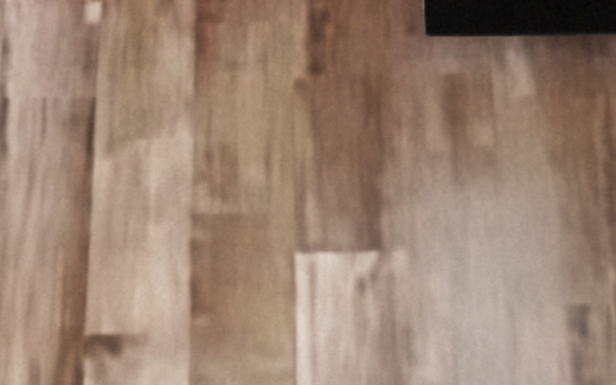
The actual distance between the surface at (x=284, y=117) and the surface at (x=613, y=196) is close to 33.0cm.
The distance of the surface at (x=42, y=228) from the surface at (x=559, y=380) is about 51.1cm.
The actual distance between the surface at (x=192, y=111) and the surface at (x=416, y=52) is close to 23.3cm.
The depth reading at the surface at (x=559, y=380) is 94.5cm.
